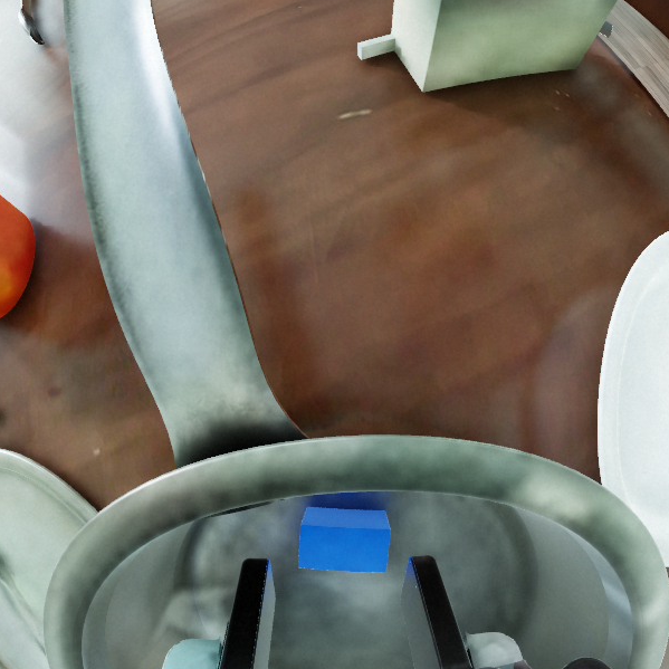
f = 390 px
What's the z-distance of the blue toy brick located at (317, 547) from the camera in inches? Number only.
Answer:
4.4
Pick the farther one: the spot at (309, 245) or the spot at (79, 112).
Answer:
spot at (309, 245)
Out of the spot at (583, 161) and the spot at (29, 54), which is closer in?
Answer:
spot at (583, 161)
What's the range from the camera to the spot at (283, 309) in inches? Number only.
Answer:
5.6
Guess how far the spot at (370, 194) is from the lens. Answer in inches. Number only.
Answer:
5.8
